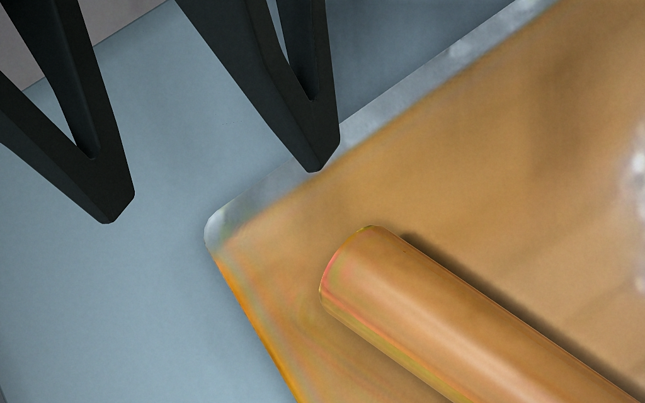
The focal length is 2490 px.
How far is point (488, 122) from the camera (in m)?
0.66
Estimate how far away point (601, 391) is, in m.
0.60
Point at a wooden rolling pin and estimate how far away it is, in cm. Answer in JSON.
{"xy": [427, 329], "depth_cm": 62.2}
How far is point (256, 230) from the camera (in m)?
0.68
